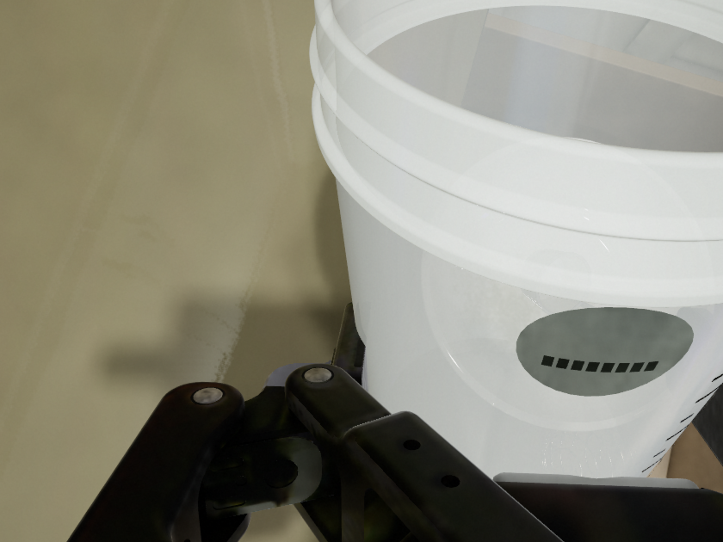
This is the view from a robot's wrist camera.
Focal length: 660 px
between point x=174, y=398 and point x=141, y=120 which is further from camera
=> point x=141, y=120
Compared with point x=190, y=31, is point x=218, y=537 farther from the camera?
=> no
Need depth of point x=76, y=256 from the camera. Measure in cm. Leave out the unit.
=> 24.6
